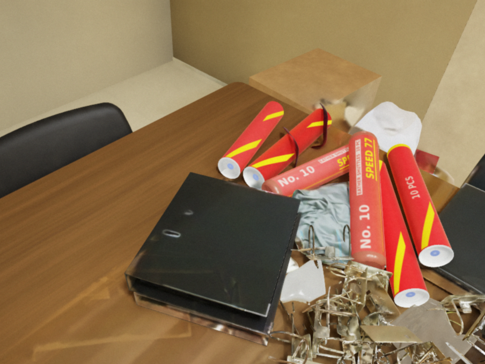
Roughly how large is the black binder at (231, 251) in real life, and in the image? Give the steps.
Real size ≈ 28.3 cm
Edges: (154, 228), (282, 266)
Apparent size = √((282 − 154)² + (266 − 228)²) = 134 px
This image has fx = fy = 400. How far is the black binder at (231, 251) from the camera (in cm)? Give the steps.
Depth = focal length × real size / apparent size = 400 × 28.3 / 134 = 84.5 cm
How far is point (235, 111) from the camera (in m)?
1.38
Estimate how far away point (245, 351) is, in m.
0.78
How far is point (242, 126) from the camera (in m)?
1.32
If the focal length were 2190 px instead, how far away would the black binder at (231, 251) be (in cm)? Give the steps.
Depth = focal length × real size / apparent size = 2190 × 28.3 / 134 = 462.5 cm
